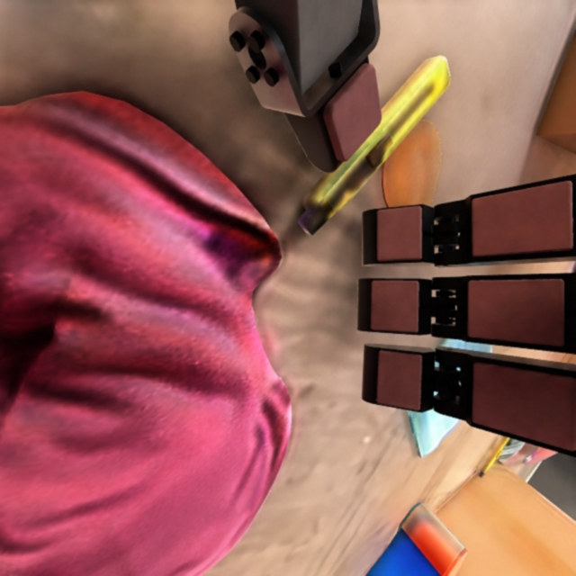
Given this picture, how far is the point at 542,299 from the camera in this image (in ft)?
0.341

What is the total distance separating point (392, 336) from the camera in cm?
20.5

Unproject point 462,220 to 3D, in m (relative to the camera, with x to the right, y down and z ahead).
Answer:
(0.076, -0.029, 0.126)

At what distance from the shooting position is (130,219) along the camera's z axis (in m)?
0.080

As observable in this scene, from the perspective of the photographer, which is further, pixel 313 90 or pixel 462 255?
pixel 462 255

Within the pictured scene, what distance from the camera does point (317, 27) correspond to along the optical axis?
0.229 feet

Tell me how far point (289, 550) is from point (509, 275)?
0.887ft

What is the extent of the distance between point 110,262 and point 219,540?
0.523 ft

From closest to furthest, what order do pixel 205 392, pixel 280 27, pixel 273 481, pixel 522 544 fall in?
pixel 280 27, pixel 205 392, pixel 273 481, pixel 522 544

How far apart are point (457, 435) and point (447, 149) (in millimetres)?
357

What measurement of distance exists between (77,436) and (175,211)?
7.3 cm

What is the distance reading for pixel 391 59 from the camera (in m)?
0.125

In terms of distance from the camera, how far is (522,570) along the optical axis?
0.381 m

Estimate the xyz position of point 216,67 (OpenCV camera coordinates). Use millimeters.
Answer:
(-23, -71, 93)

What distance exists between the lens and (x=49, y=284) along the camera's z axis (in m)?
0.072

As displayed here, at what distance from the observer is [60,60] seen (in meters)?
0.075

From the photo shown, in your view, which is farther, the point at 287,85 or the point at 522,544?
the point at 522,544

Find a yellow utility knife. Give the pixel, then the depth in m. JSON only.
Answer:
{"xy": [364, 166], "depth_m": 0.126}
